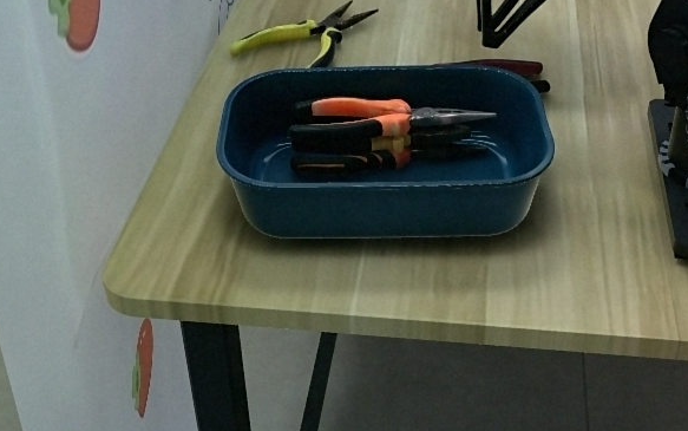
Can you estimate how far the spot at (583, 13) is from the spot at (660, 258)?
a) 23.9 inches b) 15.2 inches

b

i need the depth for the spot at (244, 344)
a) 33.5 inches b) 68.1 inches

b

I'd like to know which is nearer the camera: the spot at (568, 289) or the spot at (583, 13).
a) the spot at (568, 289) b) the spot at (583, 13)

a

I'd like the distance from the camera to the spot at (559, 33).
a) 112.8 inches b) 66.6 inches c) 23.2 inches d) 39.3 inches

d

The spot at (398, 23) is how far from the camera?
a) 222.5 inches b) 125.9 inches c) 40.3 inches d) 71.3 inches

c

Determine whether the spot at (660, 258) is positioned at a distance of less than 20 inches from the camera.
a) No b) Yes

a

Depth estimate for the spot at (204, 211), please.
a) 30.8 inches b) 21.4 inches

a

